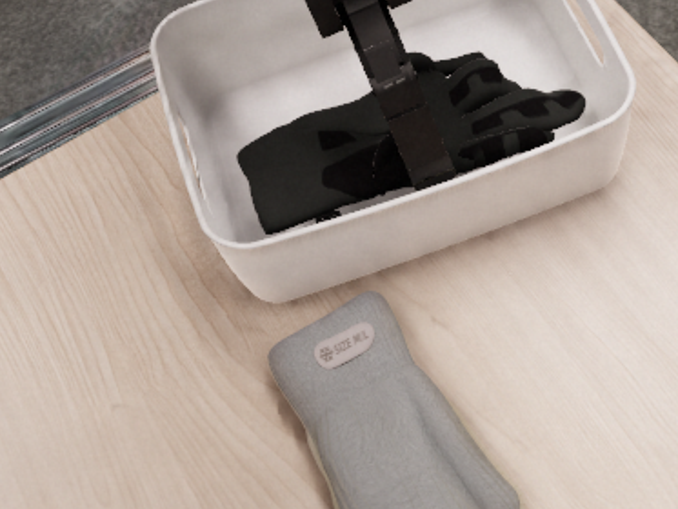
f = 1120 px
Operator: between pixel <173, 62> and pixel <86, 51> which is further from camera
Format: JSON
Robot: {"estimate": "pixel <86, 51>"}
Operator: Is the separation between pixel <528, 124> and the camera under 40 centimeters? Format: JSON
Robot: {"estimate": false}
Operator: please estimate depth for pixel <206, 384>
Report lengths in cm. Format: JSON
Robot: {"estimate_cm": 72}
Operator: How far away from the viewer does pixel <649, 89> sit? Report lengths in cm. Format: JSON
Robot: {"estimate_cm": 76}
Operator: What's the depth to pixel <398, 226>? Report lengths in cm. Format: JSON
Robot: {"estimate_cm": 67}
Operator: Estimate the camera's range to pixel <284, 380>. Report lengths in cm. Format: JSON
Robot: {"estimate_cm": 68}
